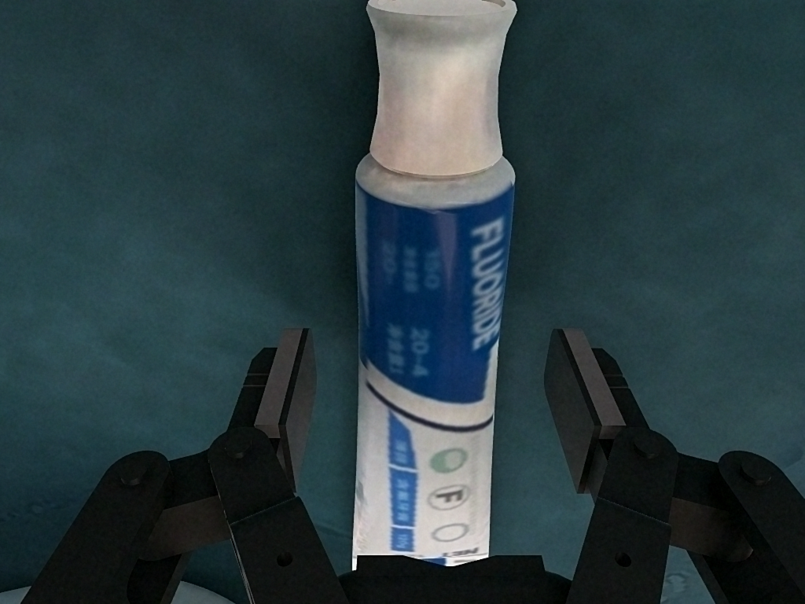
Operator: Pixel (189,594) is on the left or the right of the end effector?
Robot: left
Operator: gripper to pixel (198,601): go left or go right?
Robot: left
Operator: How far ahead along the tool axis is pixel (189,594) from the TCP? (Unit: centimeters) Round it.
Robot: approximately 1cm
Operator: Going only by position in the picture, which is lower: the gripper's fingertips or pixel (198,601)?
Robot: pixel (198,601)
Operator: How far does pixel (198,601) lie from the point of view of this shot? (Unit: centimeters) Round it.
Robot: approximately 24cm
